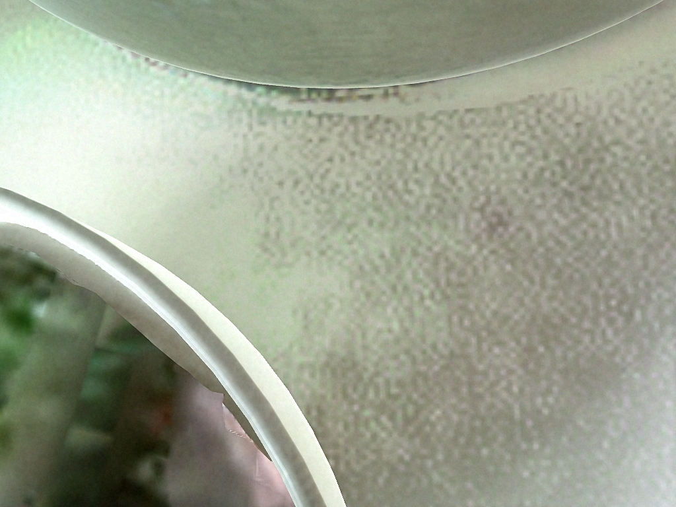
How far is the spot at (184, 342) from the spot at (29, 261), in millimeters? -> 36 mm
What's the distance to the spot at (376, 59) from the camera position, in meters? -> 0.104 m
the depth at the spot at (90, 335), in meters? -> 0.071 m
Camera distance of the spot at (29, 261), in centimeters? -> 7.5 cm
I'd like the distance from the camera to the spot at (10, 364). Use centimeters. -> 7.2 cm
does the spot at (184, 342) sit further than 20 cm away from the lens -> no
